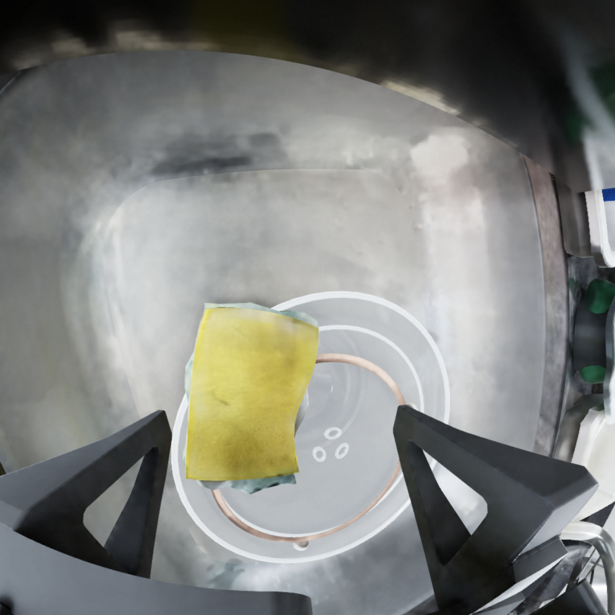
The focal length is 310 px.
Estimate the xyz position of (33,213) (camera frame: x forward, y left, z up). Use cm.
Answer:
(10.4, 13.7, 4.8)

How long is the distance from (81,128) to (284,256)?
15.3cm

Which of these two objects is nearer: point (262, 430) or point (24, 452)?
point (24, 452)

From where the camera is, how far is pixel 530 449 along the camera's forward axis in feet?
0.656

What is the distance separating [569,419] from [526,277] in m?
0.126

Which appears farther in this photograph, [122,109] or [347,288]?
[347,288]

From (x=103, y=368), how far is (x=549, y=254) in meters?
0.316

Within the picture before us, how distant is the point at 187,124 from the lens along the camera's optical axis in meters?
0.150

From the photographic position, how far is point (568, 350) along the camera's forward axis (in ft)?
0.561

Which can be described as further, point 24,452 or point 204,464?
point 204,464

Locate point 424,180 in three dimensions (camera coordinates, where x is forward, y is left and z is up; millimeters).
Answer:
(241, -103, 113)

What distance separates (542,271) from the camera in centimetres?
18.0

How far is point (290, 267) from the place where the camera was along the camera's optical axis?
0.693 feet

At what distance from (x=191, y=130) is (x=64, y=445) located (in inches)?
7.46

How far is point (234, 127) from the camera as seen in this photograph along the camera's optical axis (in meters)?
0.166

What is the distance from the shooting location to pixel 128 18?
0.033m

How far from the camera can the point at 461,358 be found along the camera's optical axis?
257 mm
